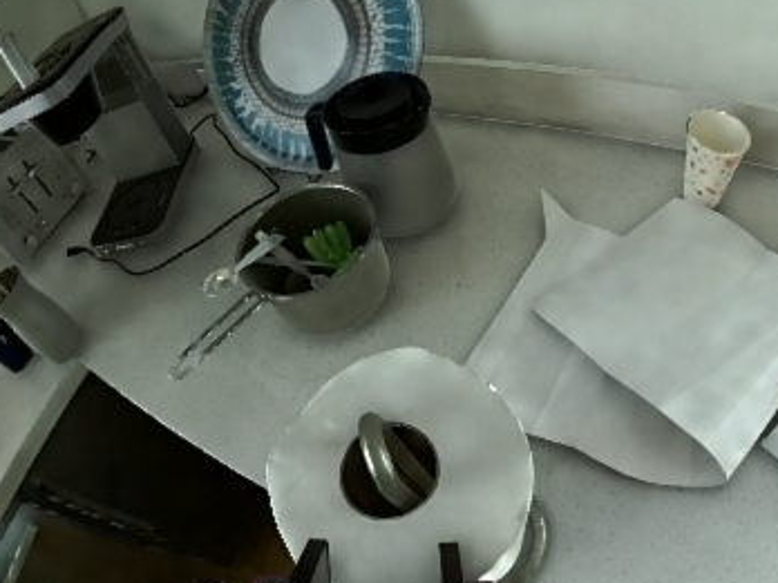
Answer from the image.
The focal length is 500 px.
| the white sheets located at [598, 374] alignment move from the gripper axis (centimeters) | right 19.4, up 2.8 |
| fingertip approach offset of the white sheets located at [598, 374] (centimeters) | 31.0 |
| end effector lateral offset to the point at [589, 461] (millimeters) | right 177 |
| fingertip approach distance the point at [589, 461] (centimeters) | 28.1 |
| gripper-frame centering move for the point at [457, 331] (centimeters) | right 5.7, up 7.2 |
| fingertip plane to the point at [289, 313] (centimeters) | 36.9 |
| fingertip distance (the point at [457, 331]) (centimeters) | 40.2 |
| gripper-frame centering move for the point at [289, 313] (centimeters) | left 13.0, up 9.1 |
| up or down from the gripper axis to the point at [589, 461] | down |
